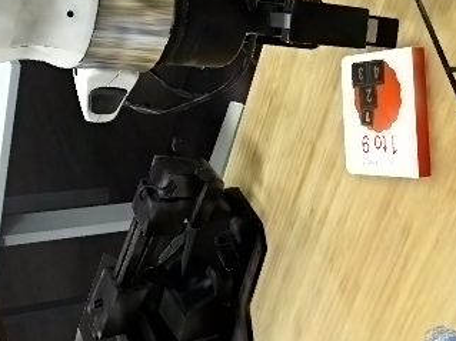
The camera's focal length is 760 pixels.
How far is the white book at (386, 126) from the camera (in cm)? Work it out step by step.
Actual size ~ 9.8 cm
Opposite edges: (382, 51), (389, 175)
Size in the image = sqrt((389 - 382)**2 + (175 - 51)**2) = 124 px
Depth = focal length * actual size / size in the image = 760 * 9.8 / 124 = 60.1 cm
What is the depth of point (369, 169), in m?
0.62
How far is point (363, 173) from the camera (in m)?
0.63
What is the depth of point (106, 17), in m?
0.43
